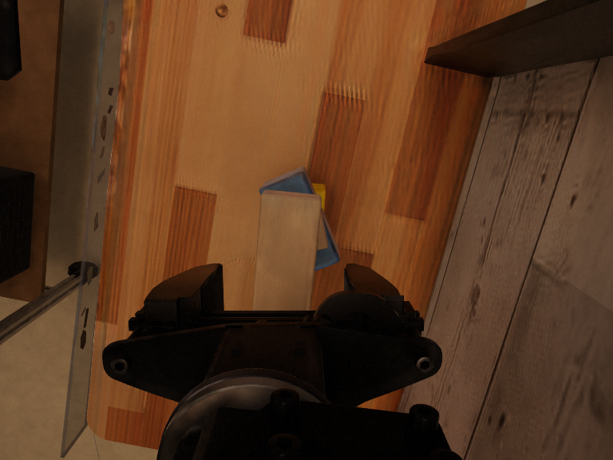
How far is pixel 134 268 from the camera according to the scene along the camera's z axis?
35.4 centimetres

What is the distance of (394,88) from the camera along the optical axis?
0.318 m

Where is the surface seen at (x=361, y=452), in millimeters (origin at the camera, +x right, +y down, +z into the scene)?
(8, 34, 71)

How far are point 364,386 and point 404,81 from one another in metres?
0.235

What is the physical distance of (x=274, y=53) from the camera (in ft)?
1.033

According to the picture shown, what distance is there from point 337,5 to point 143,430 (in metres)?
0.360

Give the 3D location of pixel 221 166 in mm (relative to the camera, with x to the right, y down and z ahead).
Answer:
(-61, -45, 334)

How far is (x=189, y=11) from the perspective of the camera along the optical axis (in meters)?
0.310

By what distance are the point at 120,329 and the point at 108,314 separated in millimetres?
15

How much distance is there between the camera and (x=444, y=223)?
34.0cm

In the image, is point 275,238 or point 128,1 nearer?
point 275,238

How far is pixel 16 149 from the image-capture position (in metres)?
0.714

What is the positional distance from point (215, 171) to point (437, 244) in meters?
0.170

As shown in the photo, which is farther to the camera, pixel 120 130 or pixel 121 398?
pixel 121 398

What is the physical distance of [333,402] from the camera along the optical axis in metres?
0.143

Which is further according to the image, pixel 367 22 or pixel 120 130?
pixel 120 130

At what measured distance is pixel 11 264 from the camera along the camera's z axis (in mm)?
704

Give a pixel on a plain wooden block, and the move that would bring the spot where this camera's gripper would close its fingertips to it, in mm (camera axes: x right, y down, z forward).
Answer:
(282, 288), offset (-2, 4, 26)
